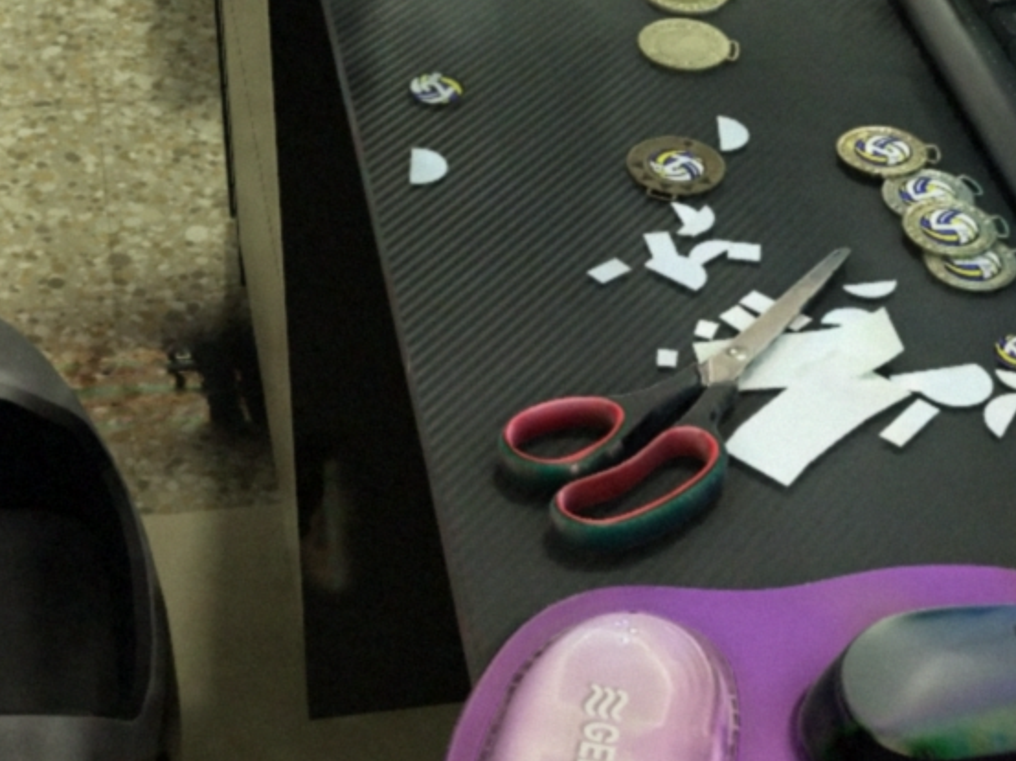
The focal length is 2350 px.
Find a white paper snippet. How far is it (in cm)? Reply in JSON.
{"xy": [967, 379], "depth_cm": 81.1}
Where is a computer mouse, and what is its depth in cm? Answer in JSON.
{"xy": [908, 717], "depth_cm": 65.7}
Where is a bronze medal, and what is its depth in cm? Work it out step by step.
Location: (688, 170)
Opposite edges: (626, 169), (725, 169)
Apparent span = 725 - 626 = 99 px
Actual span ≈ 3.7 cm
Depth = focal length · actual span / apparent span = 2350 · 3.7 / 99 = 87.8 cm
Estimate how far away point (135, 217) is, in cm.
211.6
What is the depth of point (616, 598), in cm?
71.6
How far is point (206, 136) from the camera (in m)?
2.215
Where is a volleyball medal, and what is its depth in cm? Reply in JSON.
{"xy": [959, 274], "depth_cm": 85.4}
